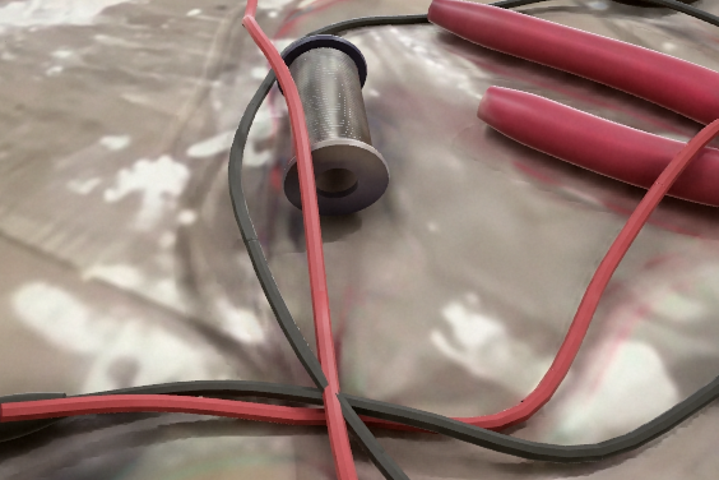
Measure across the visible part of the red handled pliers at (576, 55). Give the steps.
Real size ~ 1.4 cm
Opposite edges: (570, 72), (585, 31)
Apparent size = sqrt((585 - 570)**2 + (72 - 31)**2) = 44 px
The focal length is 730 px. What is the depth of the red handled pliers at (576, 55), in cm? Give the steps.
Depth = focal length * real size / apparent size = 730 * 1.4 / 44 = 23.2 cm
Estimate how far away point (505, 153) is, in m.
0.222
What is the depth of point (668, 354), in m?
0.171
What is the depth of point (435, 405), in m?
0.163
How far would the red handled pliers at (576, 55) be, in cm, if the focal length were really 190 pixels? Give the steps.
Depth = focal length * real size / apparent size = 190 * 1.4 / 44 = 6.0 cm
